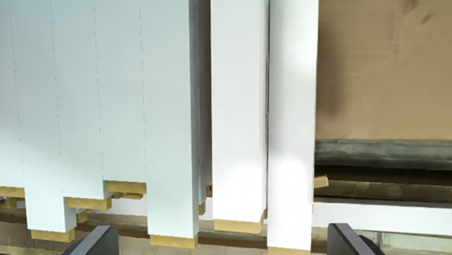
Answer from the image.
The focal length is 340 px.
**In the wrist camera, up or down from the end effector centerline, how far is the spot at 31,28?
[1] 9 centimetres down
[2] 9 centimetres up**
[2] 9 centimetres up

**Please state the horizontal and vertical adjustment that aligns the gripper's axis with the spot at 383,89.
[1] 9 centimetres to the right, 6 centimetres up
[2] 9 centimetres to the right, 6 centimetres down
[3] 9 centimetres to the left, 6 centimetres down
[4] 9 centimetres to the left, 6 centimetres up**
[1] 9 centimetres to the right, 6 centimetres up

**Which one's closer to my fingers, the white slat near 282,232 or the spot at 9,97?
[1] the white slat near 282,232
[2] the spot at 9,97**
[1] the white slat near 282,232

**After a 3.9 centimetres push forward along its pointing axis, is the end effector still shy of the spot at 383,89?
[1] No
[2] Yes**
[2] Yes

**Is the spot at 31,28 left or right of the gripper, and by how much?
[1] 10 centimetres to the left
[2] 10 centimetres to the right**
[1] 10 centimetres to the left

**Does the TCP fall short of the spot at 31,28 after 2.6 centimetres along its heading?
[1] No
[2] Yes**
[2] Yes

